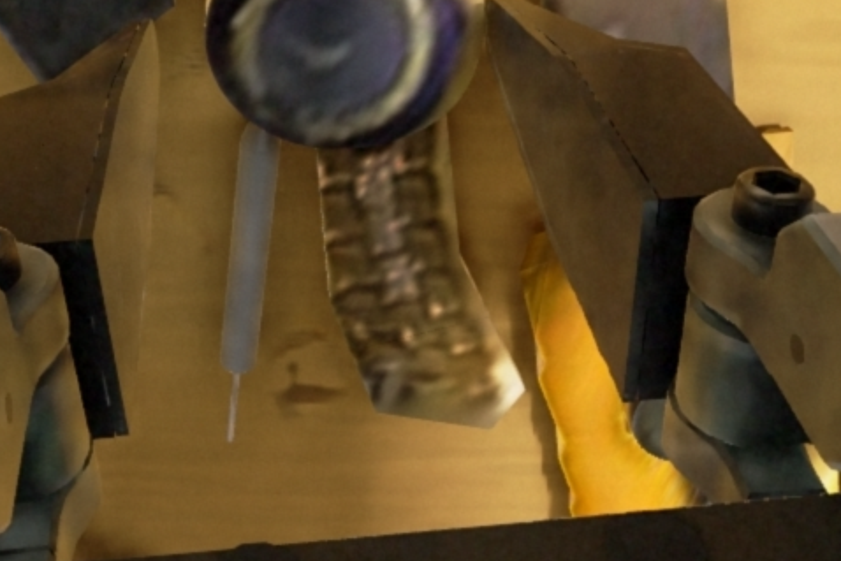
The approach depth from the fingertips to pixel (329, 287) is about 0.006 m.
